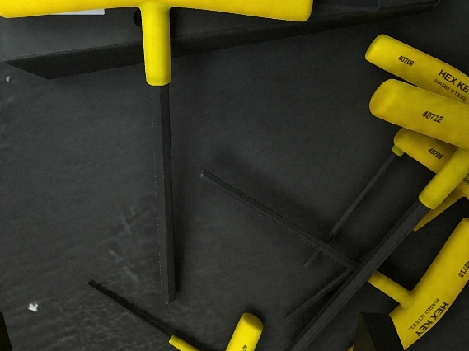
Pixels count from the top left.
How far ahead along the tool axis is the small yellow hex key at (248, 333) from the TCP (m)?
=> 0.091
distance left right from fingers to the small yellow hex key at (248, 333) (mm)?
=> right by 26
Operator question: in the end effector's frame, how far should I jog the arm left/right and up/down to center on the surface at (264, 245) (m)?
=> right by 0.034, down by 0.078
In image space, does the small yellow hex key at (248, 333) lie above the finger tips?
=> no
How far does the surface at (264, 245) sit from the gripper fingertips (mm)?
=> 140
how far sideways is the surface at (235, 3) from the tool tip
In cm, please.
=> right by 1.6
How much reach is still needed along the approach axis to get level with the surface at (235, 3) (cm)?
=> 10.0
